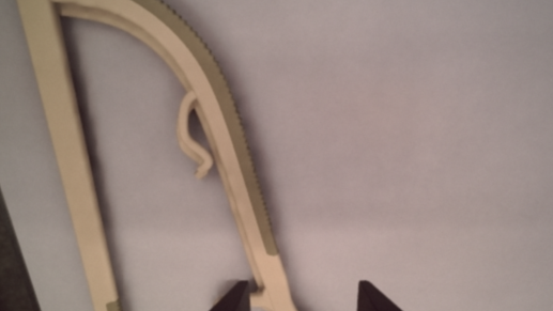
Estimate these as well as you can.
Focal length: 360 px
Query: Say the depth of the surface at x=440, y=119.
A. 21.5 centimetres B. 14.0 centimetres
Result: B.
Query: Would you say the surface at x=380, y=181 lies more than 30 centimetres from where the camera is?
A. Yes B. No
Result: B.
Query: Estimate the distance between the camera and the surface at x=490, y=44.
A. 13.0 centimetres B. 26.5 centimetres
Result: A.
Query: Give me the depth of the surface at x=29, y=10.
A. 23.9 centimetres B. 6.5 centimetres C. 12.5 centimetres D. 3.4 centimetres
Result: C.
